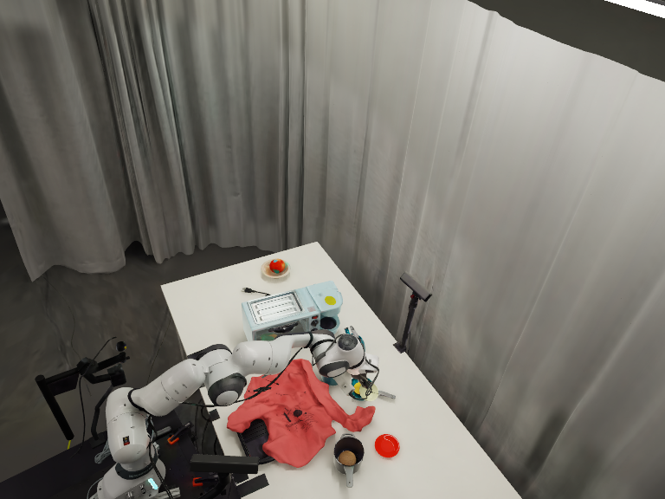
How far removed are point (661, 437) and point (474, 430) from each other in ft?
2.99

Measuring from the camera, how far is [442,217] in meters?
2.00

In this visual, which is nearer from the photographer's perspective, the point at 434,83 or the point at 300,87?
the point at 434,83

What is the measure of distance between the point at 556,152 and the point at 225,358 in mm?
1200

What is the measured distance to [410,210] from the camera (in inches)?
91.54

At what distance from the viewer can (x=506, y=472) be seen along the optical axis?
202.4 centimetres

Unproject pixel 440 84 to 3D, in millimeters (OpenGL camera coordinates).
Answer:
(422, 644, -1906)

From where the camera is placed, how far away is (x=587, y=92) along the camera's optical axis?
1.28 meters

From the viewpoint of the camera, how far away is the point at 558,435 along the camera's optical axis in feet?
5.68

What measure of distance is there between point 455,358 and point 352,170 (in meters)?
1.27

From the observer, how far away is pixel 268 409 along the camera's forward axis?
2008 millimetres

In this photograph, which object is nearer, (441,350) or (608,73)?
(608,73)

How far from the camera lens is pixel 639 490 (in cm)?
146.6

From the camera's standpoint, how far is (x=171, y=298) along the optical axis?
2530mm

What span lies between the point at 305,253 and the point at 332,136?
715 millimetres

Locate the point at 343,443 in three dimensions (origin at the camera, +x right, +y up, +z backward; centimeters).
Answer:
(4.3, -75.3, -190.6)

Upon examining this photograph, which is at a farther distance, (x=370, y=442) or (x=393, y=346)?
(x=393, y=346)
